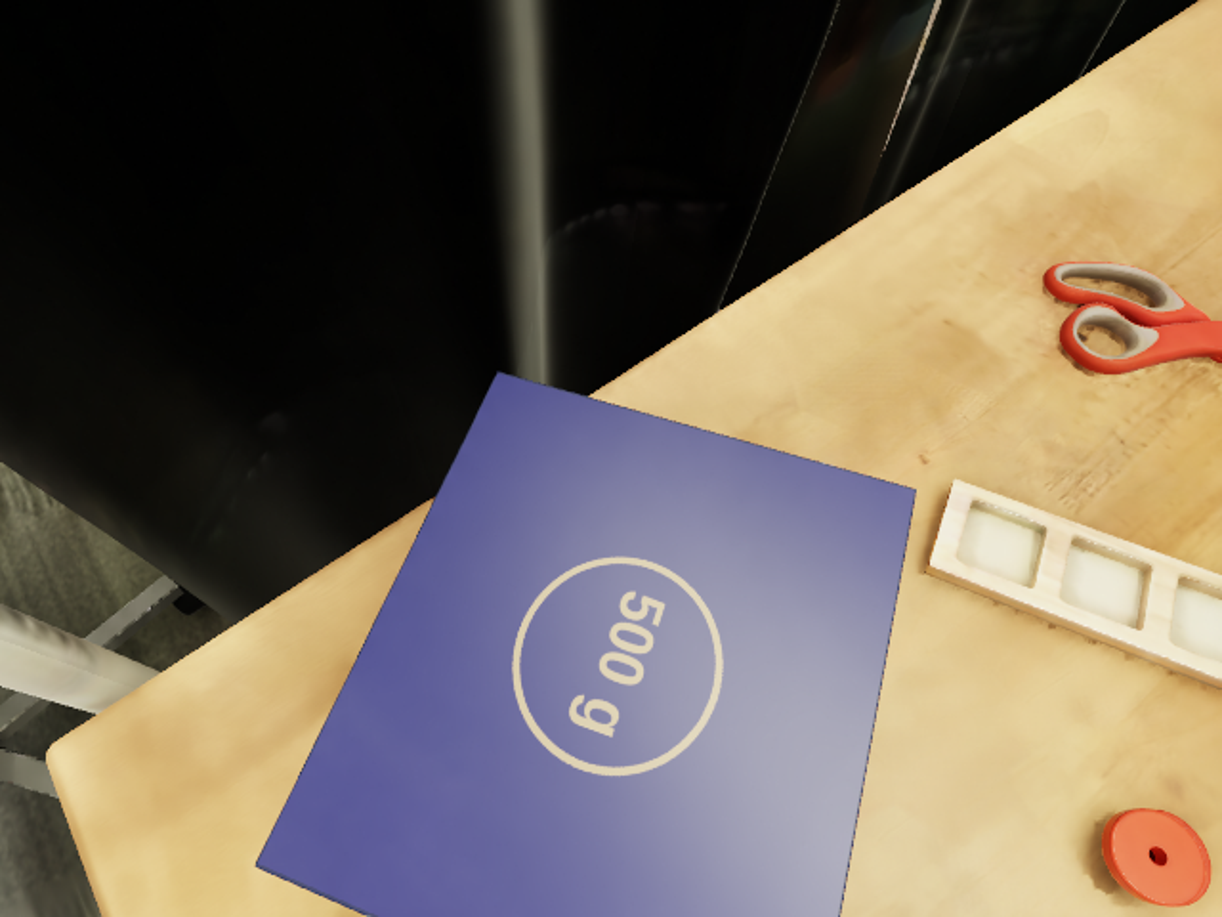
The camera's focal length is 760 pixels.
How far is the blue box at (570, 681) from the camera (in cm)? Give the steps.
Actual span: about 17.1 cm
Edges: (372, 626), (866, 765)
Apparent span = sqrt((866 - 372)^2 + (765 - 626)^2) = 513 px
Depth = focal length * actual span / apparent span = 760 * 17.1 / 513 = 25.3 cm
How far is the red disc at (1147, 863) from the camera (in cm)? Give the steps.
Actual span: about 3.7 cm
Edges: (1123, 888), (1184, 827)
Apparent span = sqrt((1184 - 1123)^2 + (888 - 827)^2) = 86 px
Depth = focal length * actual span / apparent span = 760 * 3.7 / 86 = 32.7 cm
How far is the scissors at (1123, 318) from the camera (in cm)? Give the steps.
Actual span: about 8.2 cm
Edges: (1065, 318), (1210, 318)
Apparent span = 1210 - 1065 = 145 px
Depth = focal length * actual span / apparent span = 760 * 8.2 / 145 = 43.0 cm
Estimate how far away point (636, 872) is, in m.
0.228
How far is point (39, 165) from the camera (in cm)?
28.4
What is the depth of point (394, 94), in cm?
29.2
